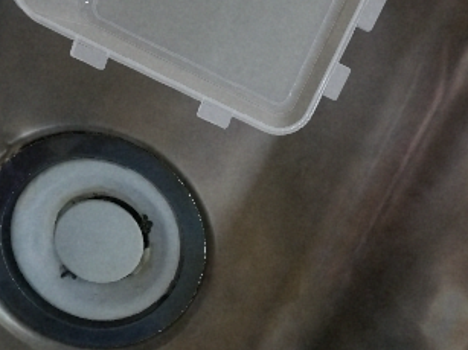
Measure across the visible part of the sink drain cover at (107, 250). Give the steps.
Actual span ≈ 14.2 cm
Edges: (35, 178), (156, 299)
Span in the image = sqrt((156 - 35)^2 + (299 - 178)^2) = 171 px
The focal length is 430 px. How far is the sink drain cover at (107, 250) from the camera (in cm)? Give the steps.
Depth = focal length * actual span / span in the image = 430 * 14.2 / 171 = 35.7 cm
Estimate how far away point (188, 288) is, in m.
0.364
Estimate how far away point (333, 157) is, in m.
0.319
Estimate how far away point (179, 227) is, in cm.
36.1
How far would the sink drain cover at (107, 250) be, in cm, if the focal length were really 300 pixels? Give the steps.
Depth = focal length * actual span / span in the image = 300 * 14.2 / 171 = 24.9 cm
